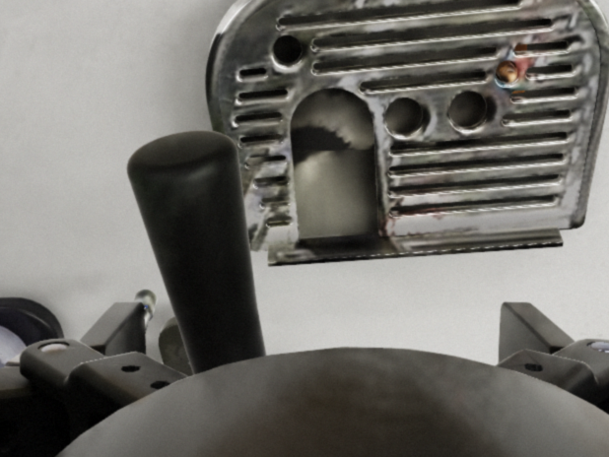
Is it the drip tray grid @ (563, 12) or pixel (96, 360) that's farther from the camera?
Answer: the drip tray grid @ (563, 12)
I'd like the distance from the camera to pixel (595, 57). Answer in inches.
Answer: 13.5 in
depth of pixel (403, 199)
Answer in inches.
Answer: 14.9 in
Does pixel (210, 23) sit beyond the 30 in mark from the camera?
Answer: no
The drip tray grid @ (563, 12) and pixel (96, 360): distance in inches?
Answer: 11.3 in
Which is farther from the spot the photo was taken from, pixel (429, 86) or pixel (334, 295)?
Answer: pixel (334, 295)
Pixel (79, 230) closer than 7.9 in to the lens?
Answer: no
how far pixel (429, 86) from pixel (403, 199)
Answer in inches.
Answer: 2.3 in
